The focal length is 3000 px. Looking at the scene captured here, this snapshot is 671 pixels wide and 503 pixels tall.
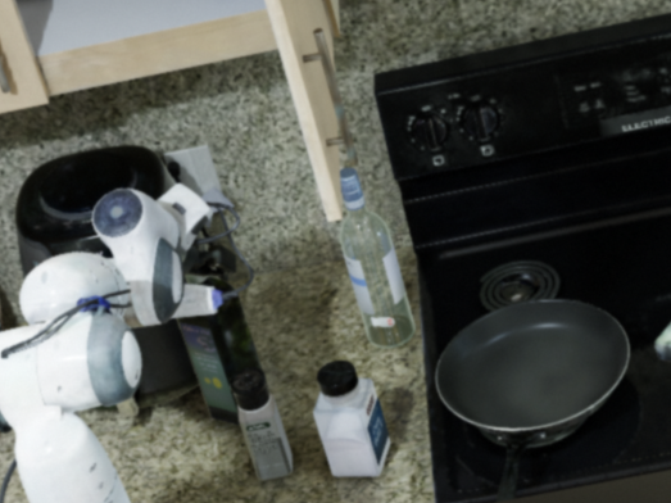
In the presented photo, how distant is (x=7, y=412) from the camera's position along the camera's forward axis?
3.591 meters

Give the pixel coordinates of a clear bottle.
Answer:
(386, 293)

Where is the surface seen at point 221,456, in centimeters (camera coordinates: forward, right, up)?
(435.9, -16.6, -29.7)

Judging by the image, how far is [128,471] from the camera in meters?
4.379

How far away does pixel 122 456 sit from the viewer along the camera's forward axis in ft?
14.467

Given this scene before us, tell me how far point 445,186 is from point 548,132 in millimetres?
190

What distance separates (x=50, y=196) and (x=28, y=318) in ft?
2.419

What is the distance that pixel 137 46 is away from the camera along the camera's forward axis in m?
4.073

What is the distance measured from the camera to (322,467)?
14.073 ft

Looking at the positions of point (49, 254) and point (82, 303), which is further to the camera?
point (49, 254)

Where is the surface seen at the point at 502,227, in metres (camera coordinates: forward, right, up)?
(4.511, 0.251, 0.036)

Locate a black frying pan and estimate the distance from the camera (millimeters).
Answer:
(575, 372), 4221 millimeters

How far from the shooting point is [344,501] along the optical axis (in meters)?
4.224

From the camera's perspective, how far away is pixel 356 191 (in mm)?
4307

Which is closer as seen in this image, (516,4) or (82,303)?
(82,303)

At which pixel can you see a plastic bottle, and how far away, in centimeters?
[358, 409], 417.4 centimeters

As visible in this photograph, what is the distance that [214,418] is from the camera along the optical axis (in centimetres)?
442.0

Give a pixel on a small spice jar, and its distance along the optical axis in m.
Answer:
(259, 424), 4.227 m

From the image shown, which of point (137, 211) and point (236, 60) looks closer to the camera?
point (137, 211)

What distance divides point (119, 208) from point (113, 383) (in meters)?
0.444

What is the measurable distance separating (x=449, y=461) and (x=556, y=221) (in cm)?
51.0
